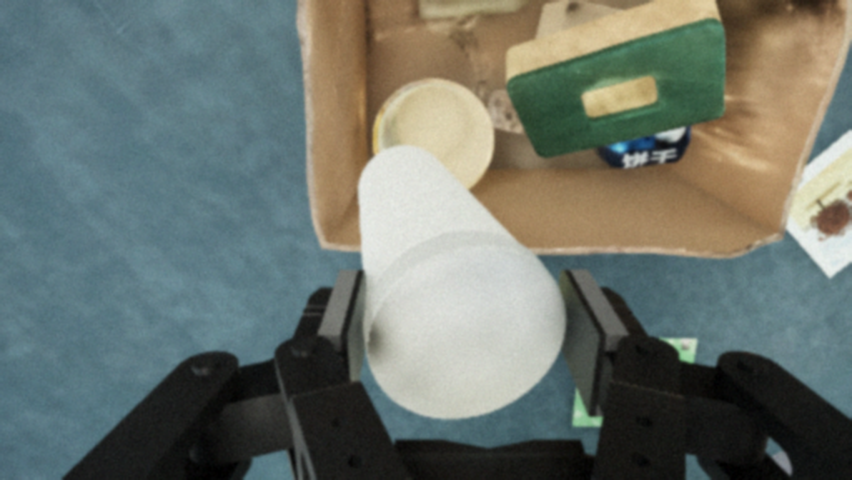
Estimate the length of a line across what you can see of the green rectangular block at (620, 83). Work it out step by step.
Actual span ≈ 7.6 cm
Opposite edges: (604, 16), (635, 139)
Span in pixels = √((635 - 604)² + (139 - 16)²) = 127 px
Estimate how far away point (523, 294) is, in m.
0.14
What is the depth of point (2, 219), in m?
0.44
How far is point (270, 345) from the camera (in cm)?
48.3
